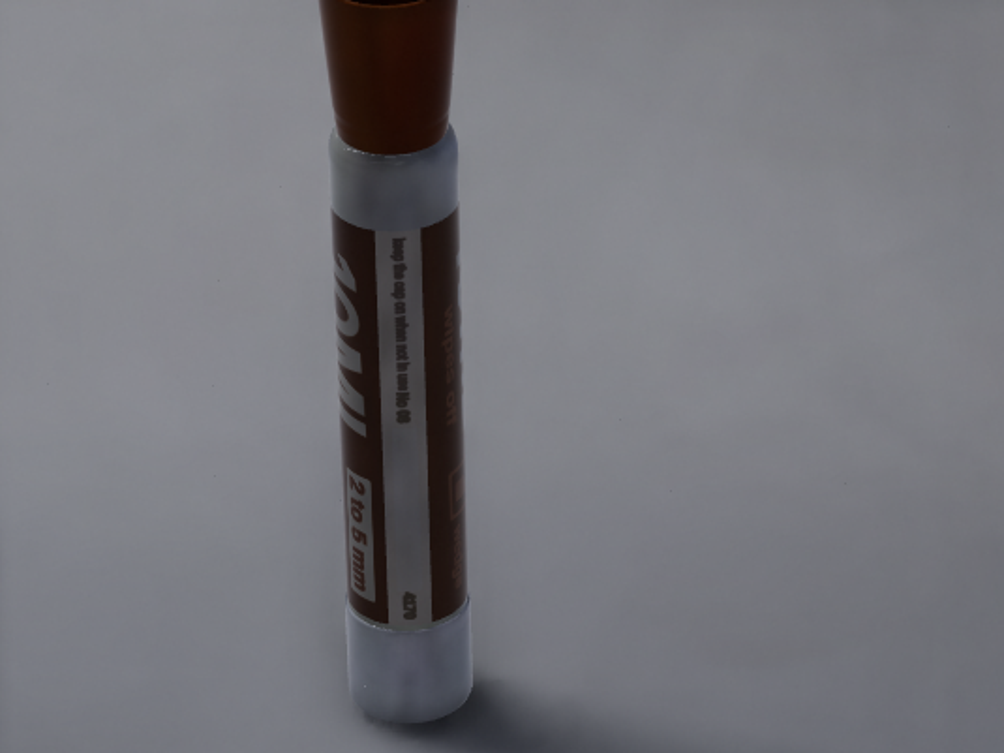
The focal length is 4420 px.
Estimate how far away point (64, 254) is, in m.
0.737
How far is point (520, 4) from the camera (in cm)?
81.0
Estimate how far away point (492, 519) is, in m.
0.673
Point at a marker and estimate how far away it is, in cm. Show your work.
Location: (393, 350)
Endpoints: (339, 425), (465, 421)
Size in the image = √((465 - 339)² + (425 - 421)²) = 126 px
Actual size ≈ 1.7 cm
Distance = focal length × actual size / size in the image = 4420 × 1.7 / 126 = 59.6 cm
